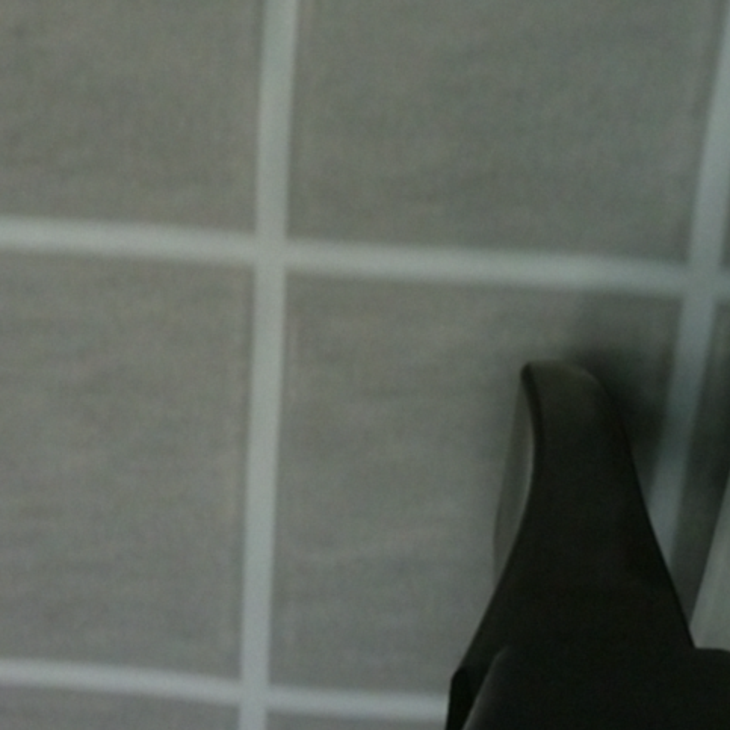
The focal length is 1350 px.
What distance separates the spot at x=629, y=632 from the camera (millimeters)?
80 mm.

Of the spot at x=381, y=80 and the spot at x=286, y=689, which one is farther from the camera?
The spot at x=286, y=689.

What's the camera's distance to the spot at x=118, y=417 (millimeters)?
129 mm.

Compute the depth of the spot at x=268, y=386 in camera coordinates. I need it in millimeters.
127 mm.

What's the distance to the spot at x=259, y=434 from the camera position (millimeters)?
129 mm.

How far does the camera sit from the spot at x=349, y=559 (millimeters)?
134 mm.

